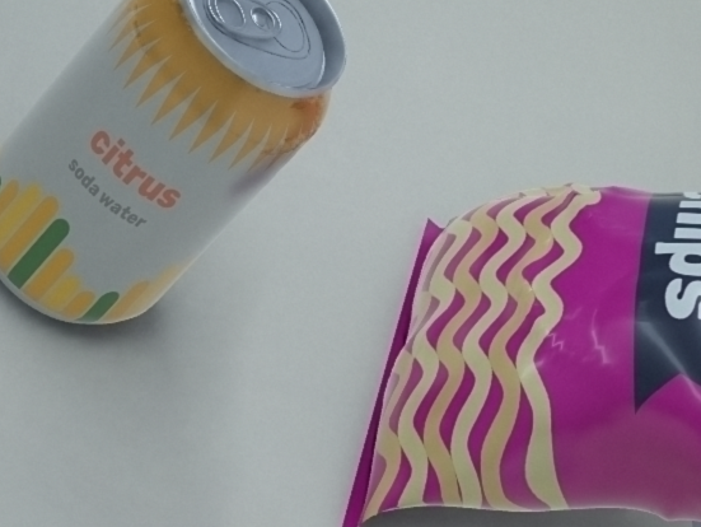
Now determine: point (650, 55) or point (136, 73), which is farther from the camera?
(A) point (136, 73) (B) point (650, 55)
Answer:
B
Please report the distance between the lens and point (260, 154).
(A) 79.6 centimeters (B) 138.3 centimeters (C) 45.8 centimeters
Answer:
A
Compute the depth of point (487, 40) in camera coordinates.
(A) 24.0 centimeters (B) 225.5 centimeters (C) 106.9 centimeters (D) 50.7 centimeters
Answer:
C
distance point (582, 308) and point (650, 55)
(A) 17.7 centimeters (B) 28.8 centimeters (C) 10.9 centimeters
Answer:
B
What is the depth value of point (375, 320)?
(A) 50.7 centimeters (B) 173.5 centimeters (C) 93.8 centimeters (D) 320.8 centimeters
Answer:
C
